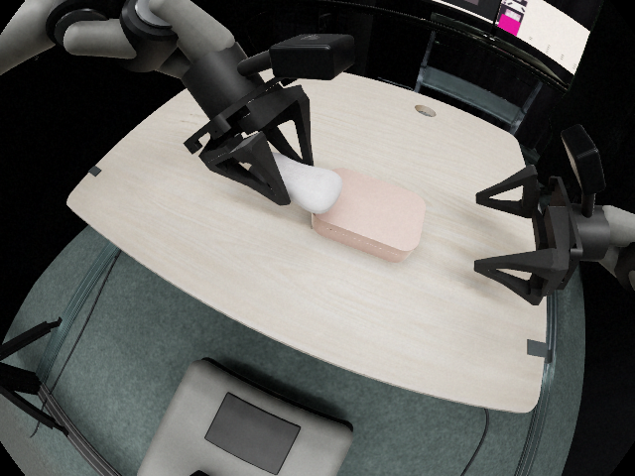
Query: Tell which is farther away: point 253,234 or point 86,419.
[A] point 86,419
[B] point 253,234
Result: A
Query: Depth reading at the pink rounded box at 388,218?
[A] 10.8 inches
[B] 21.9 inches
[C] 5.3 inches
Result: A
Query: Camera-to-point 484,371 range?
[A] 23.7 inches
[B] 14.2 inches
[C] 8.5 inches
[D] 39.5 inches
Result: C
